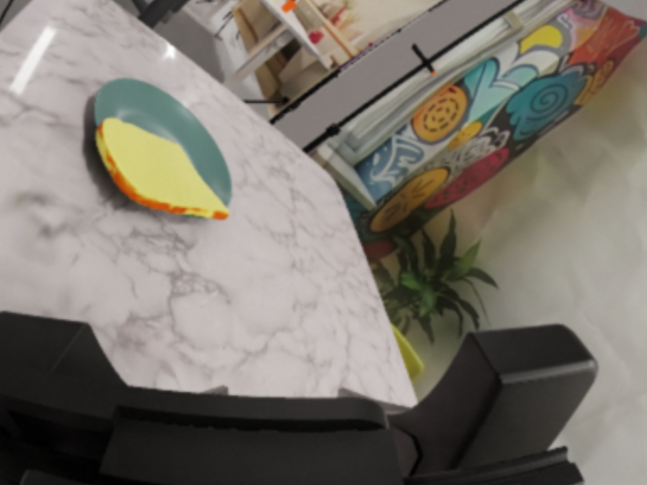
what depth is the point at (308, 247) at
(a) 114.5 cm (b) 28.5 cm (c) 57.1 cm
c
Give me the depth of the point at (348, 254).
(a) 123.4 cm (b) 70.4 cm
b
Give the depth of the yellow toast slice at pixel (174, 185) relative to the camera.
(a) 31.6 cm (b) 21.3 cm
a
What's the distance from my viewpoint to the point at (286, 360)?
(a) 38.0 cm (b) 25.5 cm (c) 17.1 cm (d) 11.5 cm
a
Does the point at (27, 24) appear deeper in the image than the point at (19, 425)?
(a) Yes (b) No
a
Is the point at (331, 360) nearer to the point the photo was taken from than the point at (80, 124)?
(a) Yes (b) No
b
